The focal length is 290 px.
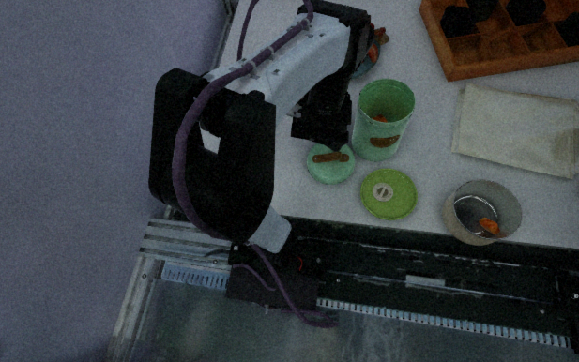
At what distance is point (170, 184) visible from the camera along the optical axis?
24.1 centimetres

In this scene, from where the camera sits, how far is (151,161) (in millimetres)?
241

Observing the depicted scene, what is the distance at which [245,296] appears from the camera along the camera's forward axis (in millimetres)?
579

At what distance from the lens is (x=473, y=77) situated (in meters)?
0.728

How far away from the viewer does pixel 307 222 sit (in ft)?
2.144

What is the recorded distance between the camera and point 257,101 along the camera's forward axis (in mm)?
201

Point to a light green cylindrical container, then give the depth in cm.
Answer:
[387, 138], 57.9 cm

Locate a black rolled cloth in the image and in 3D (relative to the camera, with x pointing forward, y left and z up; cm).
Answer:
(455, 21), at (72.3, -40.8, 39.3)

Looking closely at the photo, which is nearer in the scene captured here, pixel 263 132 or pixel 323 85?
pixel 263 132

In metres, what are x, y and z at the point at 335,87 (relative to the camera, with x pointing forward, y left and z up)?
(0.415, -0.065, 0.132)

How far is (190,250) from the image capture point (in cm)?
64.7

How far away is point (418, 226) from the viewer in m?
0.611

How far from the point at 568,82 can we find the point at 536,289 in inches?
19.58

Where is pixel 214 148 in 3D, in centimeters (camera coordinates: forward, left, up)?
(74.3, 19.1, 8.3)

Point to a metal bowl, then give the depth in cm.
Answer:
(469,206), 60.4 cm

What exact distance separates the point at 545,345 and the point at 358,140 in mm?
483

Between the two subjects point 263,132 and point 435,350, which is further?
point 435,350

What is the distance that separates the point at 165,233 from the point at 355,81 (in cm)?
60.5

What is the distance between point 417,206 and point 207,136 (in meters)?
0.530

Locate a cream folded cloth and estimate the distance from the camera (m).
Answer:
[512, 119], 0.664 m

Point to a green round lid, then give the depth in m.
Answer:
(378, 195), 0.631 m
